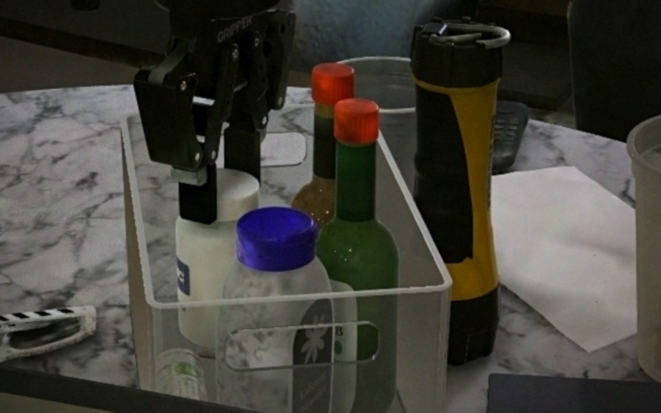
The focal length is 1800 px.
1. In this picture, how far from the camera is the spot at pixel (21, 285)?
1.158 m
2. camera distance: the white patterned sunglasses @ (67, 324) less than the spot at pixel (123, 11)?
Yes
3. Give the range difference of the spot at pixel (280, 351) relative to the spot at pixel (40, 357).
-0.167 m
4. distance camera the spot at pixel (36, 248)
1.207 m
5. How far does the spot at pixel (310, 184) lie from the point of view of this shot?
1.023 m
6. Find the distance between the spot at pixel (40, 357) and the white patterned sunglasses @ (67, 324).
0.031 m
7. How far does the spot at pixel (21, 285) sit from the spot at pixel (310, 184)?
0.240 m
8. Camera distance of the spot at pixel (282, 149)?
1.364 m
